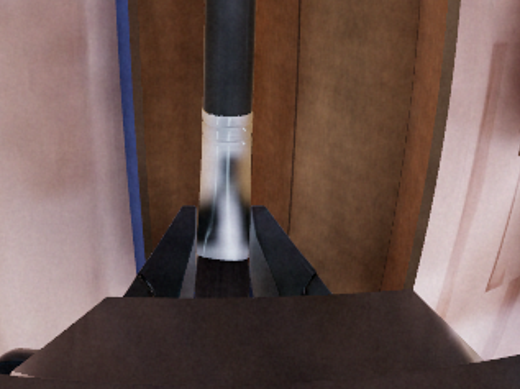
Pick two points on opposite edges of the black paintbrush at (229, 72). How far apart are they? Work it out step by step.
Actual size ~ 1.3 cm
Opposite edges: (203, 71), (254, 73)
Size in pixels = sqrt((254 - 203)**2 + (73 - 71)**2) = 51 px
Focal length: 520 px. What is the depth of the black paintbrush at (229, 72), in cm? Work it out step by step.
Distance = focal length * actual size / size in pixels = 520 * 1.3 / 51 = 13.3 cm
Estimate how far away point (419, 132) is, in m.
0.10
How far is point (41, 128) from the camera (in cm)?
15.9
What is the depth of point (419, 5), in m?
0.10
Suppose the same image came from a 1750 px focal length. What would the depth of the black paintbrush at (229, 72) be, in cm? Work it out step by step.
Distance = focal length * actual size / size in pixels = 1750 * 1.3 / 51 = 44.6 cm
